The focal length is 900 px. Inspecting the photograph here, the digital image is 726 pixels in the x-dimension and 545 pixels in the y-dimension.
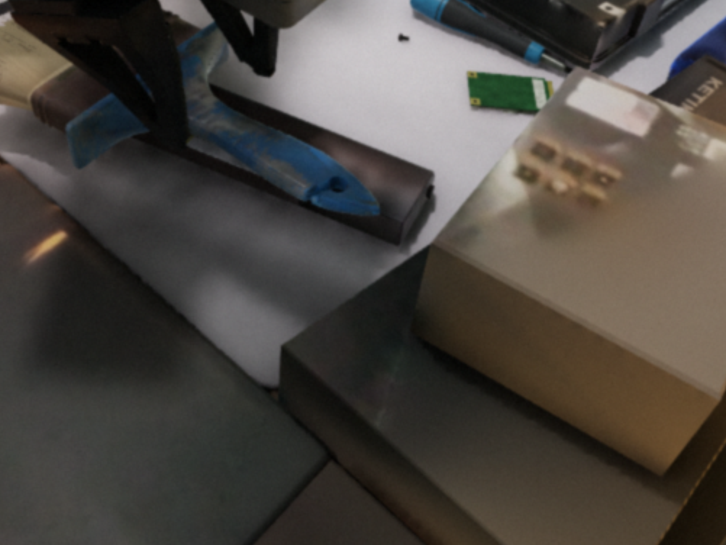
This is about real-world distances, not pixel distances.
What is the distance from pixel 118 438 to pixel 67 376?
0.121 feet

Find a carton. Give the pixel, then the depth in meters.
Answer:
[587, 202], 0.333 meters

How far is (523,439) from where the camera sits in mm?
330

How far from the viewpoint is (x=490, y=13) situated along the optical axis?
56.5 cm

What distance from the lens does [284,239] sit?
43.5cm

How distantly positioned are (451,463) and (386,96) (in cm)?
25.3

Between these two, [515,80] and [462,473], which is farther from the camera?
[515,80]

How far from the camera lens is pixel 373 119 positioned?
49.6cm

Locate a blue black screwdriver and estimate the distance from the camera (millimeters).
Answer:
[439, 2], 546 millimeters

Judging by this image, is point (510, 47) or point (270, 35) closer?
point (270, 35)

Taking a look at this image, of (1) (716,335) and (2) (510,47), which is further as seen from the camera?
(2) (510,47)

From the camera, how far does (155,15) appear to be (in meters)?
0.345

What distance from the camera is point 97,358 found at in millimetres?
379

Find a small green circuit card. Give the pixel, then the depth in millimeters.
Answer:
(487, 96), 513 millimeters

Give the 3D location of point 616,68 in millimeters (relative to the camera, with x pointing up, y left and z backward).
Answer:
(126, -157, -549)

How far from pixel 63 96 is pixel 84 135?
0.084 feet

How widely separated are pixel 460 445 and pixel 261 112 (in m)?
0.218

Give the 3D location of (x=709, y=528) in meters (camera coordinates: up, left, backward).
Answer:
(-0.105, -0.143, -0.363)

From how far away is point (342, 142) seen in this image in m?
0.455

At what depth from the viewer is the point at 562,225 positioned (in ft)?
1.064
